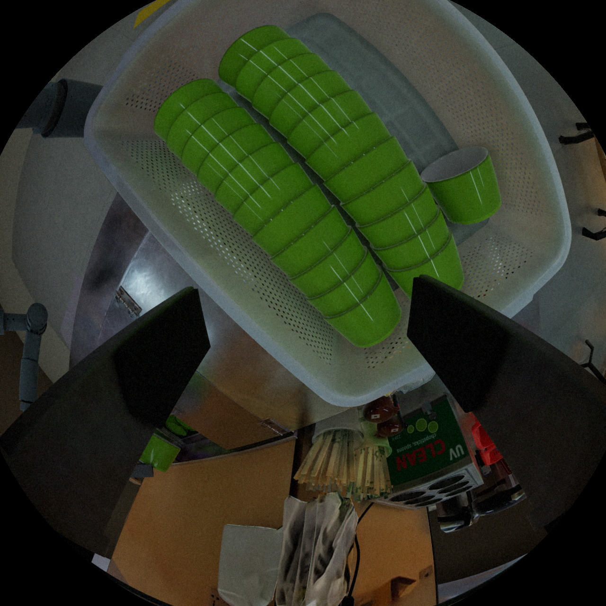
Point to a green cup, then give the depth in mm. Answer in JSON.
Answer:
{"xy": [451, 174], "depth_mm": 268}

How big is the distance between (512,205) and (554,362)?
14.46 inches

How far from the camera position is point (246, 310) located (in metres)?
0.237

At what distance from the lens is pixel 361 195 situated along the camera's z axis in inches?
8.69

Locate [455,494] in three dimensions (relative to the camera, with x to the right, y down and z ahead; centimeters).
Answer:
(51.8, 65.0, 47.2)

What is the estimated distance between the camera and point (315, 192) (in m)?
0.239

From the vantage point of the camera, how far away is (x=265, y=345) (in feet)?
0.832

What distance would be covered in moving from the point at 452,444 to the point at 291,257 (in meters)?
0.546

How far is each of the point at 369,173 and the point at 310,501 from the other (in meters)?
0.469

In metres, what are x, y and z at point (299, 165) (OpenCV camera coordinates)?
(-0.004, -0.161, 0.240)

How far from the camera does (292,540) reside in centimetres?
21.9

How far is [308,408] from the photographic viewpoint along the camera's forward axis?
15.73 inches

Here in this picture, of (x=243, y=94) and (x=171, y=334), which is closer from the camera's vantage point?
(x=171, y=334)

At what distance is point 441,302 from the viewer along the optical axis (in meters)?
0.069

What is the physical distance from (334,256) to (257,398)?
0.974ft

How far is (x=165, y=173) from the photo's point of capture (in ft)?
0.747

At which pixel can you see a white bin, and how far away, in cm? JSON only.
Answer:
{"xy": [399, 94], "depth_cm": 22.3}

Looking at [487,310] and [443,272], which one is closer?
[487,310]

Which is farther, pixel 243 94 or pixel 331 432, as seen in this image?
pixel 331 432
